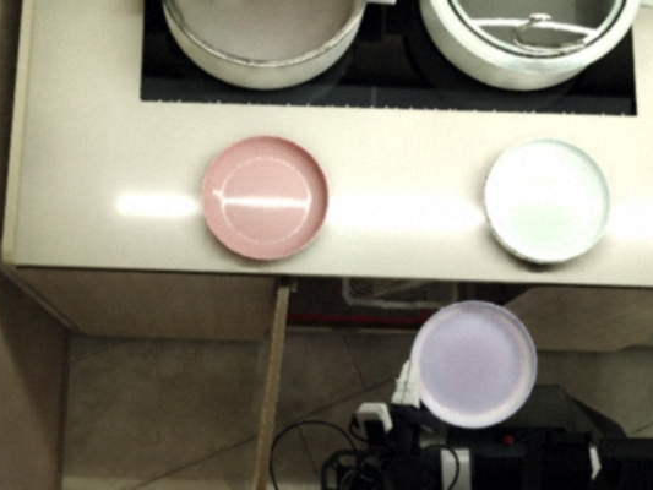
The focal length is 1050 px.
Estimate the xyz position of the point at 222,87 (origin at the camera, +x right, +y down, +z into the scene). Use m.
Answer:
(-0.164, -0.248, 1.650)

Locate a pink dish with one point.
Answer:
(272,203)

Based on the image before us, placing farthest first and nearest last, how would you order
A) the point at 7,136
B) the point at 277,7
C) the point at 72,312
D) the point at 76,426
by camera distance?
the point at 76,426 → the point at 72,312 → the point at 7,136 → the point at 277,7

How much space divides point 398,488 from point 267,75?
25.00 inches

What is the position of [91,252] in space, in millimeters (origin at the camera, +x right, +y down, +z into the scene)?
(-356, 12, 1581)

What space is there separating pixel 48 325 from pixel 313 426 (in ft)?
2.187

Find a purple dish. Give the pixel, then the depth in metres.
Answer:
(474, 352), 1.643 metres

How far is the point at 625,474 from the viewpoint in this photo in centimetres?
149.8

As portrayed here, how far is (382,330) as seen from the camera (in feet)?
7.940

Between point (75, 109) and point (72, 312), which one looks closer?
point (75, 109)

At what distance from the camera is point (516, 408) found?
1624 mm

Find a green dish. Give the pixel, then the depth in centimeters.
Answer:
[531, 191], 164.1 centimeters

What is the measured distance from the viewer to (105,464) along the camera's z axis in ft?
7.862

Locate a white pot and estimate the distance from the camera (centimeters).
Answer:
(257,74), 158.0 centimeters

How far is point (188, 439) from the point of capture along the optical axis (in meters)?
2.424

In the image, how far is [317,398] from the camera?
97.15 inches

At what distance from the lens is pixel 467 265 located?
1.625 m

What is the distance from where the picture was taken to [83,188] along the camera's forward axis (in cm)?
160.1

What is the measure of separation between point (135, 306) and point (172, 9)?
63.6 centimetres

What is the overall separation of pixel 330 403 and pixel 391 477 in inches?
39.93

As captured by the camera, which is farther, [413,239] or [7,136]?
[7,136]
